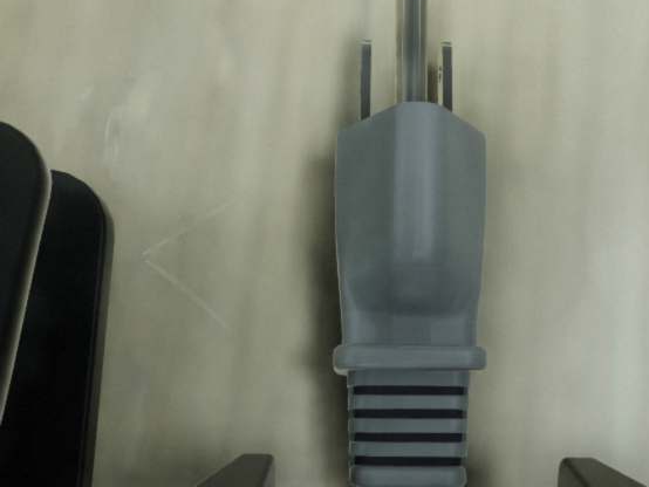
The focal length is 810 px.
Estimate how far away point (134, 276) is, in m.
0.13
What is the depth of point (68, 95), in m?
0.13
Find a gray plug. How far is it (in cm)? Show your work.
Location: (383, 205)
Opposite edges: (335, 232), (486, 232)
Size in pixels = 486 - 335 = 151 px
Actual size: about 2.2 cm
Depth = focal length * actual size / size in pixels = 810 * 2.2 / 151 = 11.8 cm
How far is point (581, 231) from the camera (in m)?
0.13
